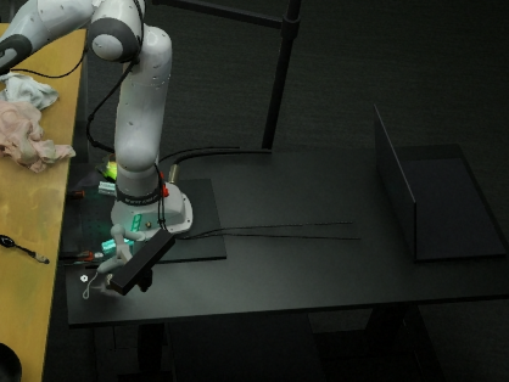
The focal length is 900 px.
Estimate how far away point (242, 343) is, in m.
2.919
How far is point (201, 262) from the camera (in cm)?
240.6
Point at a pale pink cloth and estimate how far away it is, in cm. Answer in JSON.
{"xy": [9, 138], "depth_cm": 247.1}
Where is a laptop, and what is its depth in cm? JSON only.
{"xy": [434, 208], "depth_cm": 253.5}
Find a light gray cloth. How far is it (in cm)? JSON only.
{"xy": [43, 95], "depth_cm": 264.8}
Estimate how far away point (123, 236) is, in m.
2.311
